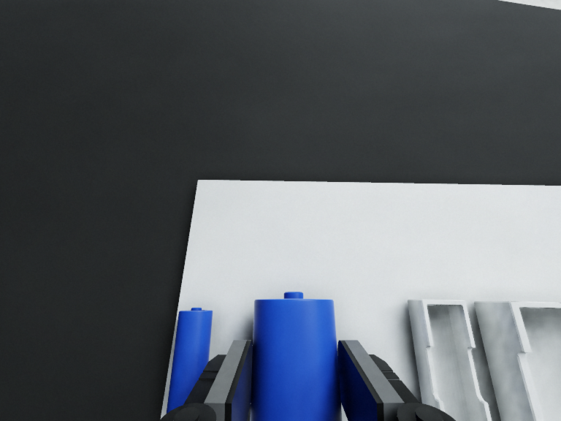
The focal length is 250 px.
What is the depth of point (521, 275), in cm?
12.2
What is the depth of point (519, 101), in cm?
16.8
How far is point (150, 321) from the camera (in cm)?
12.3
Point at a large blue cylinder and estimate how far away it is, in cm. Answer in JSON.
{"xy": [308, 360], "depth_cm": 8.2}
